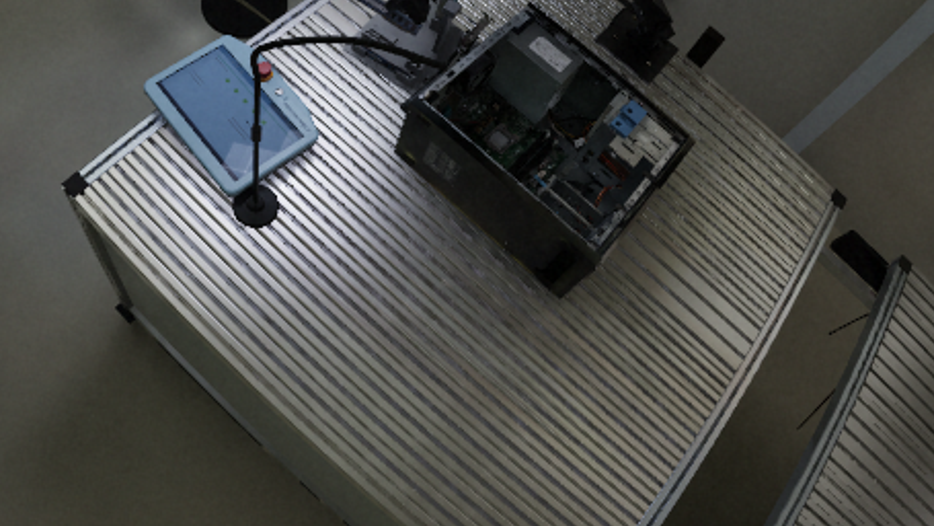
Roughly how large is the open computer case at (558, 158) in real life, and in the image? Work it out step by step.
True size ≈ 41.6 cm
Opposite edges: (454, 65), (632, 224)
Size in the image = √((632 - 454)² + (224 - 65)²) = 239 px
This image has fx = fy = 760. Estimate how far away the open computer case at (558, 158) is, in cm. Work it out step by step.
Depth = focal length × true size / size in the image = 760 × 41.6 / 239 = 132.3 cm
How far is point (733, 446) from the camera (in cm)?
215.5
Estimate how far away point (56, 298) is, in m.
1.941
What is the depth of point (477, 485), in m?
1.192
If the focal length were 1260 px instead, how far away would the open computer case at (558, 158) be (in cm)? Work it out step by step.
Depth = focal length × true size / size in the image = 1260 × 41.6 / 239 = 219.3 cm
